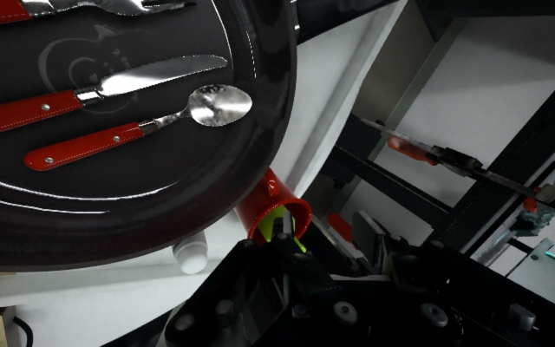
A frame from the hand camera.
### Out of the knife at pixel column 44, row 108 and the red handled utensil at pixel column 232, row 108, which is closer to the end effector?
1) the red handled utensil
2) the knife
1

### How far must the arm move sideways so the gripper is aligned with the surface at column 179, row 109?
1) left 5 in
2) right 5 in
1

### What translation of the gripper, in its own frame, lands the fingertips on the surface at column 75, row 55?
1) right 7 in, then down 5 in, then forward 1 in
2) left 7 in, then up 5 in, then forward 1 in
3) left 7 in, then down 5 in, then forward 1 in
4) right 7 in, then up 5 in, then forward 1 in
2

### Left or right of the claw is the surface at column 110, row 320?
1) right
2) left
2

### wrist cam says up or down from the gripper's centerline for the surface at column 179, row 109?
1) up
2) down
1

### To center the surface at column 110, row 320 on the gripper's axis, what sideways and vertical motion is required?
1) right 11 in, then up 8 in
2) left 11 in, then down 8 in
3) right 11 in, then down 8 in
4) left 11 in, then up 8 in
2

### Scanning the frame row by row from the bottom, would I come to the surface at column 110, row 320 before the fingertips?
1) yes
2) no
1

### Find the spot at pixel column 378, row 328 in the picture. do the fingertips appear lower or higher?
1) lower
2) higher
2

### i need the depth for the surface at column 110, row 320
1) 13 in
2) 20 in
1

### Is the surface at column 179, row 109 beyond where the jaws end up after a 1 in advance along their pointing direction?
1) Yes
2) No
1

